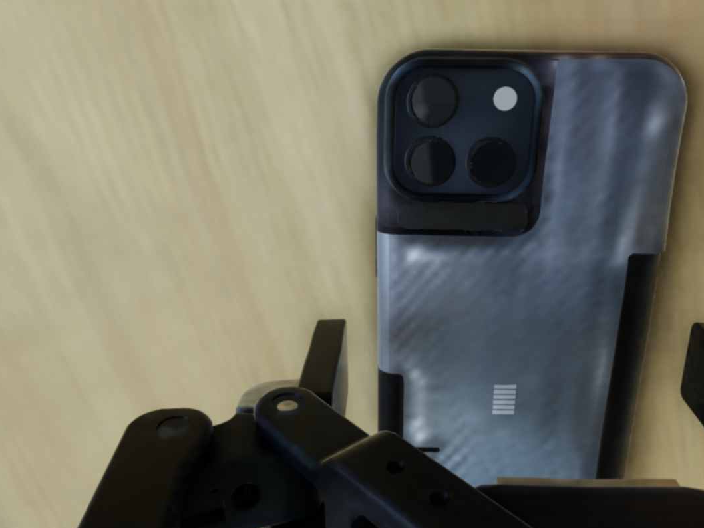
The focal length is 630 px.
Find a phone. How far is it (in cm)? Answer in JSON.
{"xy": [499, 187], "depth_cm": 15.3}
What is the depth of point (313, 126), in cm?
16.0
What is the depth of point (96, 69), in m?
0.155
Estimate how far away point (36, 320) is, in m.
0.177
